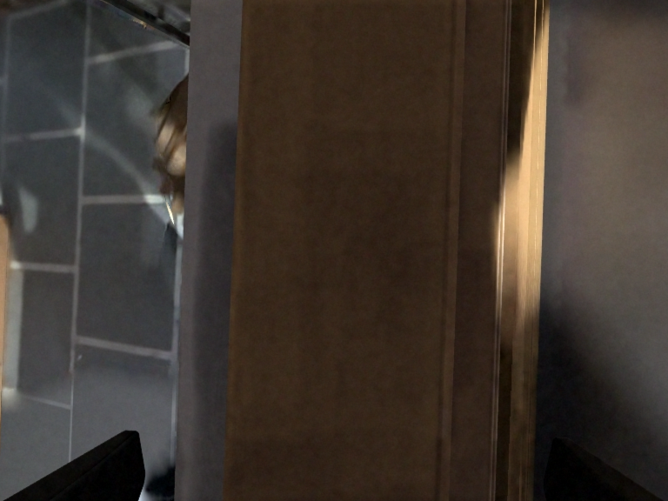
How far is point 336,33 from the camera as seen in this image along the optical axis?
0.325 feet

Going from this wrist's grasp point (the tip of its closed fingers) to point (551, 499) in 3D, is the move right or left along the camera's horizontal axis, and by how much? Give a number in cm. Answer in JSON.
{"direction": "right", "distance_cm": 4.4}

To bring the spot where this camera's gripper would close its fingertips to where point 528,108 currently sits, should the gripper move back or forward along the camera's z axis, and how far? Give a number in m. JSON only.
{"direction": "forward", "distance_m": 0.031}

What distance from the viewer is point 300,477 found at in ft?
0.322

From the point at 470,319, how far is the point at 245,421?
54 millimetres

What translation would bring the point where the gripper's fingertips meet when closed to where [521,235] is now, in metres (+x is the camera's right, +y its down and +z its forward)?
(0.049, -0.049, 0.025)

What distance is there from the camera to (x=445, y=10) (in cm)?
9.8

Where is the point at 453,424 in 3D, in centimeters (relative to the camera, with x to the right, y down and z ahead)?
(2.7, 4.0, 11.1)

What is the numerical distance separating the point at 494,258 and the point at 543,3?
0.357 ft

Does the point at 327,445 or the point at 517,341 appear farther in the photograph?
the point at 517,341

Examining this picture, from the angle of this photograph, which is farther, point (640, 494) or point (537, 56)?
point (537, 56)

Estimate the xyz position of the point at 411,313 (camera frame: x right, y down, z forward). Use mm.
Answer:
(16, 13, 98)

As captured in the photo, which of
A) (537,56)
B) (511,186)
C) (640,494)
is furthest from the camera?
(537,56)

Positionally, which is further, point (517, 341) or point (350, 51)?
point (517, 341)

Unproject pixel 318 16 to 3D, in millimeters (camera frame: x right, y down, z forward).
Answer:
(-3, -48, 99)

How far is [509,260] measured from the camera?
12.3cm

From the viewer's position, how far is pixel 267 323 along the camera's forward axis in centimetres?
9.9

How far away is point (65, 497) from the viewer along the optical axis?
8.1cm

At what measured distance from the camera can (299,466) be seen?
9.8cm

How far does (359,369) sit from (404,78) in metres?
0.059

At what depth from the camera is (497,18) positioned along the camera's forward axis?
114 mm

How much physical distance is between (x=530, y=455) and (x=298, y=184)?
0.135 meters

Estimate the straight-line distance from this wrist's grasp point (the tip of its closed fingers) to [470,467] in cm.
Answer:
3.0

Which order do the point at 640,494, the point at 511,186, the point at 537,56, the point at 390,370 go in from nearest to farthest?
1. the point at 640,494
2. the point at 390,370
3. the point at 511,186
4. the point at 537,56

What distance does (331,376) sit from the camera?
0.322 ft

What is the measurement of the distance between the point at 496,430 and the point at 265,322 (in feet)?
0.213
